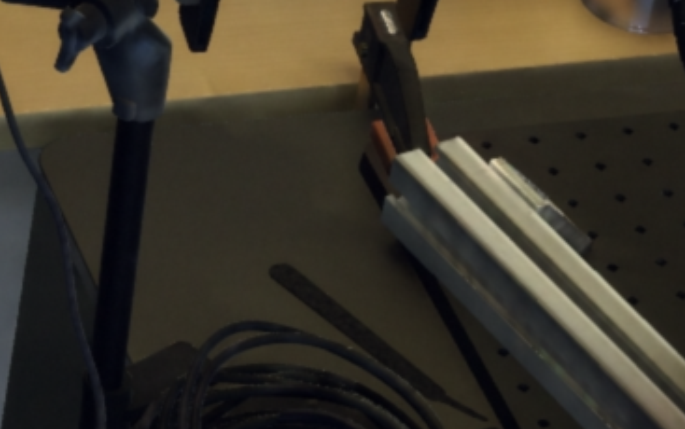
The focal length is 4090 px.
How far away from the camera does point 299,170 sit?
2005 millimetres

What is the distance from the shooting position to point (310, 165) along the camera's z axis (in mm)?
2010

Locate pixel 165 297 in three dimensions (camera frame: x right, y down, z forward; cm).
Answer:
(-8.3, 3.9, 191.2)

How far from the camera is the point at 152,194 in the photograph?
1972 millimetres

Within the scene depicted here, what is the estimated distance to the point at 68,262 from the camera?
173.4 centimetres

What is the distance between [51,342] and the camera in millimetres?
3111

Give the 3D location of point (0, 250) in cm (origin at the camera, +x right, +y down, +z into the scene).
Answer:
(-17.4, 1.9, 207.9)

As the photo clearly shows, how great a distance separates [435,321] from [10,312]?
0.281m

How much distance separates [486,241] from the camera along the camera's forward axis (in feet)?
6.220

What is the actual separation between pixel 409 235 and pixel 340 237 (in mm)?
41

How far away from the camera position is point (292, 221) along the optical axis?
1972mm

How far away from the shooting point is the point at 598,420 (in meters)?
1.849

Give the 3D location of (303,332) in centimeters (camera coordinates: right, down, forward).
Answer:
(-1.8, 5.3, 184.1)

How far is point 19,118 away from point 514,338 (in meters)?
0.285

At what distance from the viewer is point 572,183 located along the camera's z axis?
2.007 m
